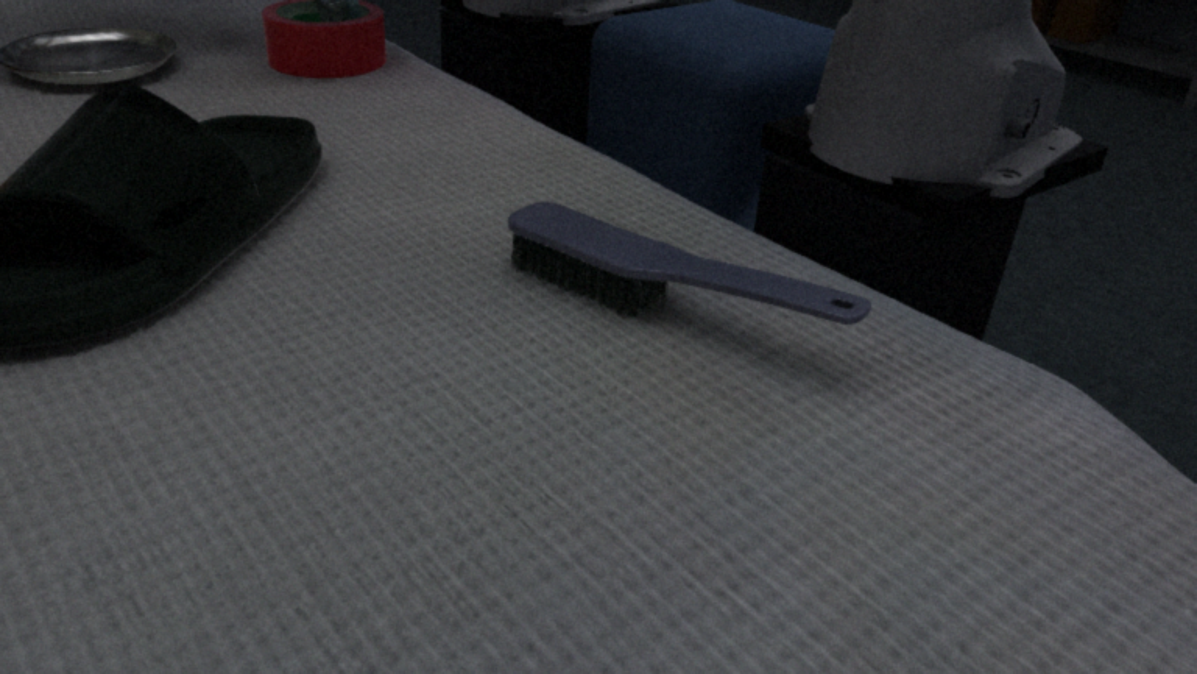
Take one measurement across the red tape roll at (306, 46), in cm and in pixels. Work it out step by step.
Actual span ≈ 10.1 cm
Opposite edges: (264, 39), (384, 39)
Span in the image = 384 − 264 = 120 px
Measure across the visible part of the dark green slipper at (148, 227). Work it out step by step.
Actual span ≈ 11.1 cm
Opposite edges: (61, 124), (197, 284)
Span in the image = √((197 − 61)² + (284 − 124)²) = 210 px
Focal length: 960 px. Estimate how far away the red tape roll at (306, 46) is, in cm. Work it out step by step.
Depth = focal length × actual span / span in the image = 960 × 10.1 / 120 = 80.8 cm
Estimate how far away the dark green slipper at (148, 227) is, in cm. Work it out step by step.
Depth = focal length × actual span / span in the image = 960 × 11.1 / 210 = 50.7 cm
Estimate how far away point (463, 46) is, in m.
1.04
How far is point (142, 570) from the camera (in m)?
0.34
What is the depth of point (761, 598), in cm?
34.6
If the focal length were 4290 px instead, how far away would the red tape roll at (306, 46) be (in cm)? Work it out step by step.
Depth = focal length × actual span / span in the image = 4290 × 10.1 / 120 = 361.1 cm
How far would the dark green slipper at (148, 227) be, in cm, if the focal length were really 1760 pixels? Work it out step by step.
Depth = focal length × actual span / span in the image = 1760 × 11.1 / 210 = 93.0 cm
